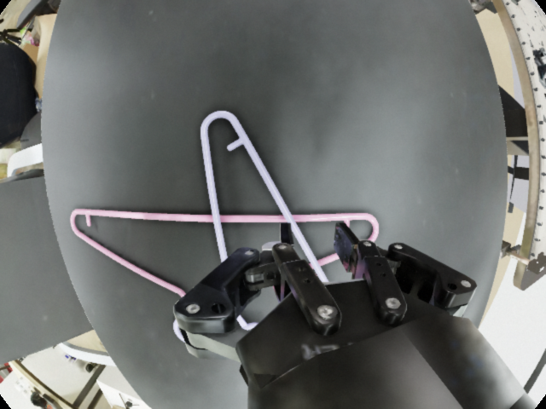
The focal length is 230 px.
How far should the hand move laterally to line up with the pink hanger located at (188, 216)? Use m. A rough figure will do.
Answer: left by 0.12 m
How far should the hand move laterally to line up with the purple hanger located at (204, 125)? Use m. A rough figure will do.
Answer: left by 0.09 m
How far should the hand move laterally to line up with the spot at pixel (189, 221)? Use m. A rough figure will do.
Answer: left by 0.12 m
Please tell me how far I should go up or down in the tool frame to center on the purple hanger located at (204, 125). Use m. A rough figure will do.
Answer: up by 0.09 m
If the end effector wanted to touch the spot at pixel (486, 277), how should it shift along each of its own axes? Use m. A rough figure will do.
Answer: right by 0.33 m / down by 0.12 m / forward by 0.05 m
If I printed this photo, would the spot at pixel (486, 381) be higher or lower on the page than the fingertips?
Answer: lower
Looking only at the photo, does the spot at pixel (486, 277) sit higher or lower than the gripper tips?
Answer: lower
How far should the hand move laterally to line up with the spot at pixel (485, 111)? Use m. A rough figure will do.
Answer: right by 0.27 m
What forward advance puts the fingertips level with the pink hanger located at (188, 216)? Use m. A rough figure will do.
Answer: roughly 0.05 m
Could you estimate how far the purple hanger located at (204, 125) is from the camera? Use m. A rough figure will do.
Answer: roughly 0.20 m
